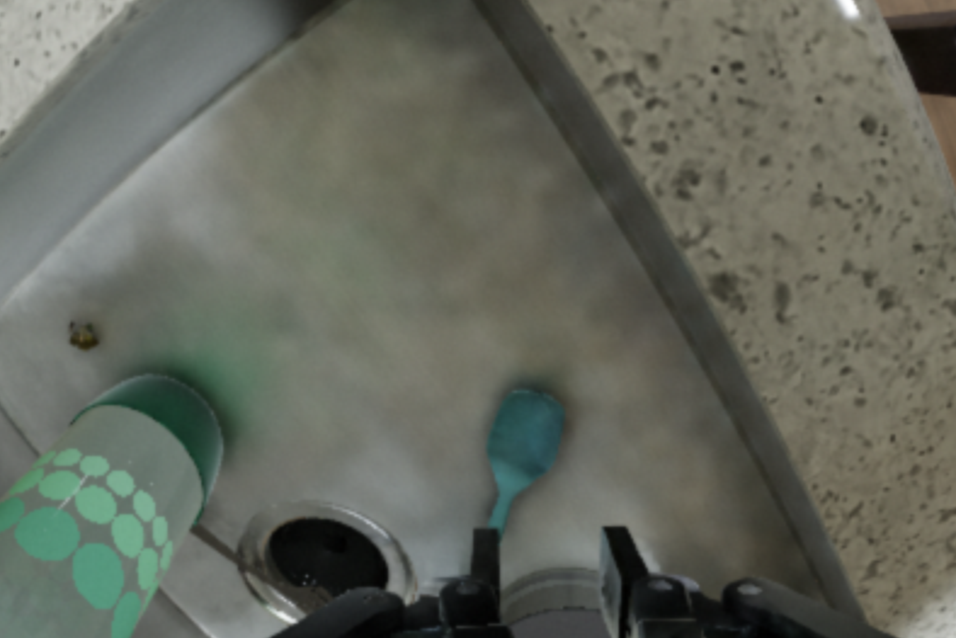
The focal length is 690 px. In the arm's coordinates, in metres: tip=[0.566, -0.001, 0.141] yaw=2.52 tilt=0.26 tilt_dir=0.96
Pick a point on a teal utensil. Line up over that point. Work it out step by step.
Teal utensil: pixel (522, 413)
Spot straight below the gripper: (526, 330)
Gap right in the image ≈ -0.002 m
Gap up in the image ≈ -0.047 m
Image right, in the arm's axes = (cos(yaw), sin(yaw)) = (cos(2.52), sin(2.52)) = (-0.813, 0.582)
Image up, in the arm's axes = (-sin(yaw), cos(yaw)) = (-0.582, -0.813)
Move = gap right × image right + gap up × image up = -0.002 × (-0.813, 0.582) + (-0.047) × (-0.582, -0.813) = (0.029, 0.037) m
New position = tip + move = (0.566, -0.001) + (0.029, 0.037) = (0.595, 0.036) m
Length of the move = √(0.029² + 0.037²) = 0.047 m
Lined up before moving (within 0.02 m)? 0.047 ≥ 0.02, so no
